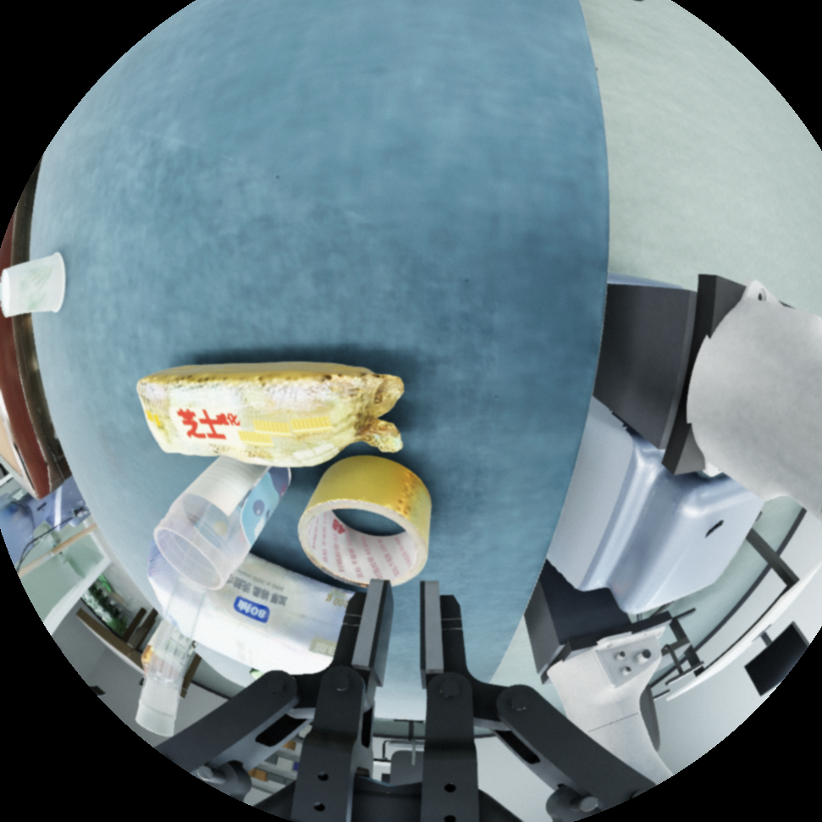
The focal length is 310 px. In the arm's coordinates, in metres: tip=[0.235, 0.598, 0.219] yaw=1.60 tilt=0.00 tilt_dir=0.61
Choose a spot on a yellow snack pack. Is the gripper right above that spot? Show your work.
Yellow snack pack: at (290, 417)
Going straight down, the gripper lands at: (418, 442)
Gap right in the image ≈ -0.066 m
Gap up in the image ≈ 0.042 m
Image right, in the arm's axes = (cos(yaw), sin(yaw)) = (cos(1.60), sin(1.60)) = (-0.029, 1.000)
Image up, in the arm's axes = (-sin(yaw), cos(yaw)) = (-1.000, -0.029)
Move = gap right × image right + gap up × image up = -0.066 × (-0.029, 1.000) + 0.042 × (-1.000, -0.029) = (-0.040, -0.067) m
Goal = tip + move = (0.235, 0.598) + (-0.040, -0.067) = (0.195, 0.531) m
Length of the move = √((-0.040)² + (-0.067)²) = 0.078 m
Lined up (within 0.02 m)? 0.078 ≥ 0.02, so no
